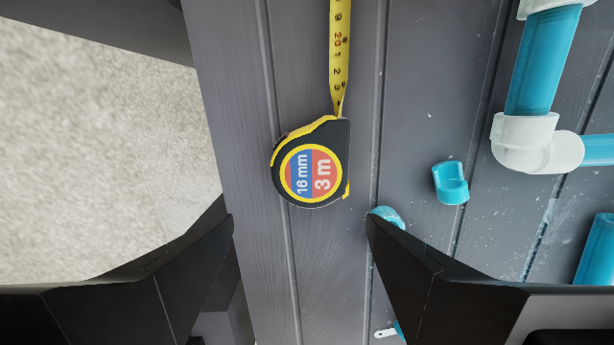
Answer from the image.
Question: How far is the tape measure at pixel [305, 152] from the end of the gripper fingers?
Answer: about 4.5 cm

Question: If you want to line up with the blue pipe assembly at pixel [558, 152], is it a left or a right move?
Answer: right

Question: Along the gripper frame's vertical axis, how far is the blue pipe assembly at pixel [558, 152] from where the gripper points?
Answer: up by 3.1 cm

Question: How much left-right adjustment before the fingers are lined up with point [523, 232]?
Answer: right by 20.7 cm

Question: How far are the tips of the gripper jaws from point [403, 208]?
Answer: about 11.6 cm

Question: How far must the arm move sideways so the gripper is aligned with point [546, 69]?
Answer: right by 14.2 cm

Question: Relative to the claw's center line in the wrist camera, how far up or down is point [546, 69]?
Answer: up by 8.0 cm

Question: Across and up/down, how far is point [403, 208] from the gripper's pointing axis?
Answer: right by 9.1 cm / down by 3.0 cm

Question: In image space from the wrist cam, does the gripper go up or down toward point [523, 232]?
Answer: down

